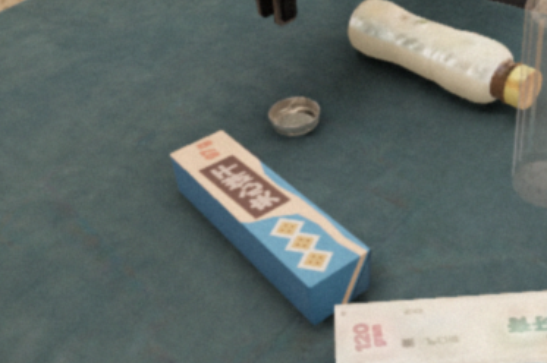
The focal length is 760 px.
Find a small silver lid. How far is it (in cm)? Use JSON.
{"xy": [282, 111], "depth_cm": 77.7}
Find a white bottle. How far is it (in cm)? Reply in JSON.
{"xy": [456, 69], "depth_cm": 74.2}
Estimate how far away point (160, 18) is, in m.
0.970
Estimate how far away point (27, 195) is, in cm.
70.5
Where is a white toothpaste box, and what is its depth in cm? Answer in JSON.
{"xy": [418, 349], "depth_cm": 48.8}
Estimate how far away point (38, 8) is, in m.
1.019
